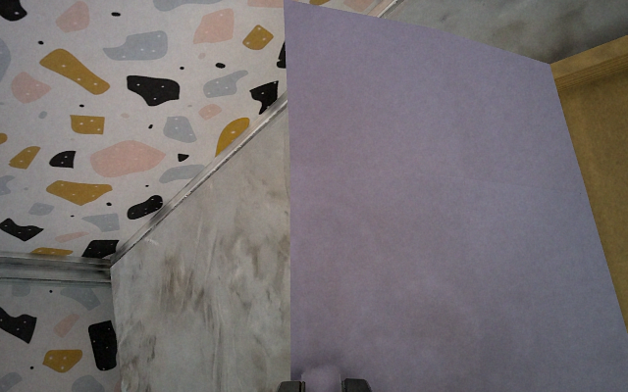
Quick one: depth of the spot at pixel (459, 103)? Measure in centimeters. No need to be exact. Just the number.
14
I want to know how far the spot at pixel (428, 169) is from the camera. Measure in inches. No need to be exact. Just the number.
5
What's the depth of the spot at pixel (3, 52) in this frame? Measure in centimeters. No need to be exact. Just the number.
32
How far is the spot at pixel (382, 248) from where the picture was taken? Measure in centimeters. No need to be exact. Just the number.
12
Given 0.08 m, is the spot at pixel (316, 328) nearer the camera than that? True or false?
False.
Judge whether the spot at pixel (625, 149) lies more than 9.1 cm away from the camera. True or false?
True.
